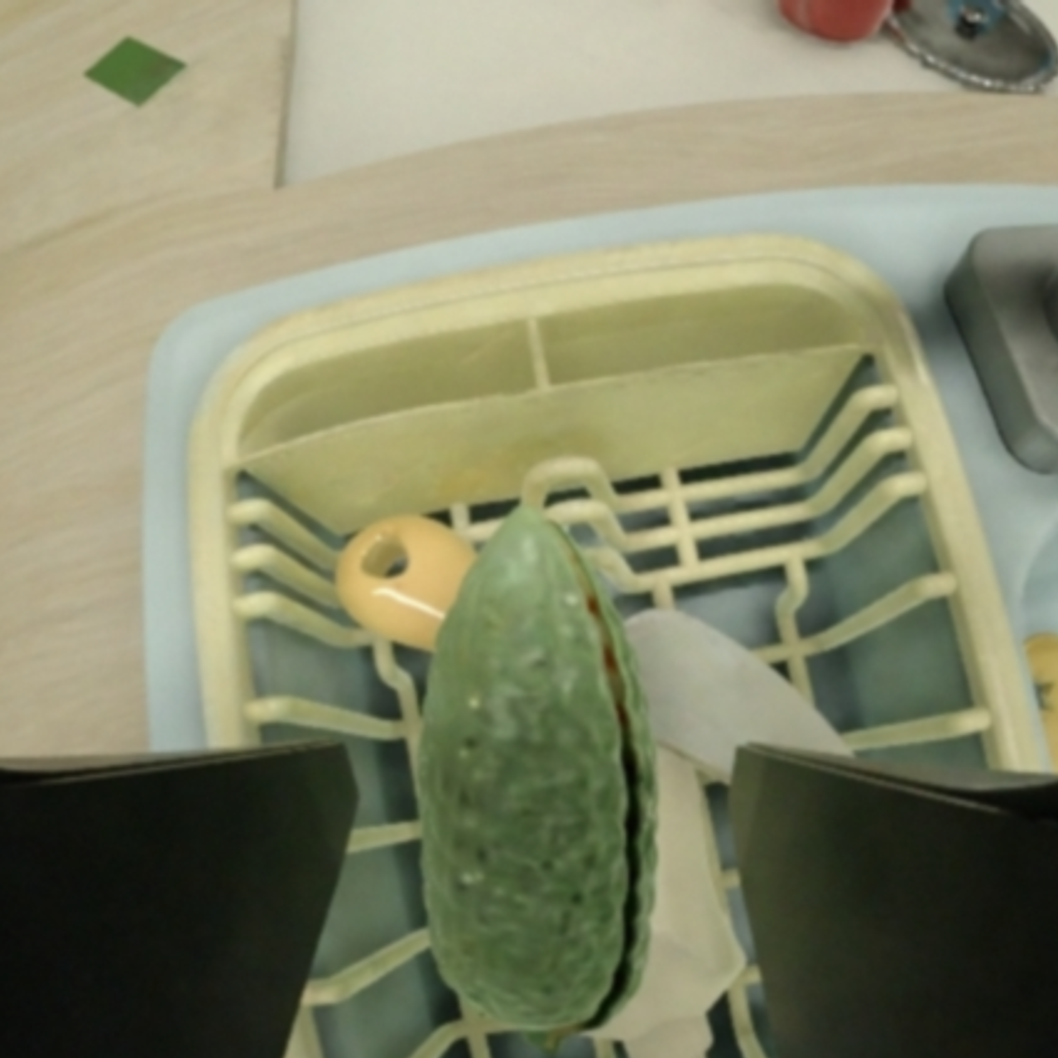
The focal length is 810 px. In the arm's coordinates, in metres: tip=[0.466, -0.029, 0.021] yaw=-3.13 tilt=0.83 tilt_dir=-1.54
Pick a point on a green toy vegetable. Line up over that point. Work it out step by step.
Green toy vegetable: pixel (500, 711)
Going straight down, the gripper lands at: (545, 771)
Error right in the picture ~ -0.007 m
Error up in the picture ~ 0.009 m
Picture right, in the arm's axes = (cos(yaw), sin(yaw)) = (cos(-3.13), sin(-3.13)) = (-1.000, -0.012)
Picture up, in the arm's axes = (-sin(yaw), cos(yaw)) = (0.012, -1.000)
Move = error right * picture right + error up * picture up = -0.007 * (-1.000, -0.012) + 0.009 * (0.012, -1.000) = (0.007, -0.009) m
Goal = tip + move = (0.466, -0.029) + (0.007, -0.009) = (0.473, -0.038) m
Length of the move = sqrt(0.007**2 + (-0.009)**2) = 0.011 m
Already lined up (within 0.02 m)? 0.011 < 0.02, so yes
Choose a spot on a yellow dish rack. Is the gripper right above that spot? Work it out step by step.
Yellow dish rack: pixel (396, 388)
Going straight down, the gripper lands at: (545, 771)
Error right in the picture ~ -0.034 m
Error up in the picture ~ 0.076 m
Picture right, in the arm's axes = (cos(yaw), sin(yaw)) = (cos(-3.13), sin(-3.13)) = (-1.000, -0.012)
Picture up, in the arm's axes = (-sin(yaw), cos(yaw)) = (0.012, -1.000)
Move = error right * picture right + error up * picture up = -0.034 * (-1.000, -0.012) + 0.076 * (0.012, -1.000) = (0.035, -0.076) m
Goal = tip + move = (0.466, -0.029) + (0.035, -0.076) = (0.501, -0.105) m
Length of the move = sqrt(0.035**2 + (-0.076)**2) = 0.084 m
Lined up (within 0.02 m)? 0.084 >= 0.02, so no
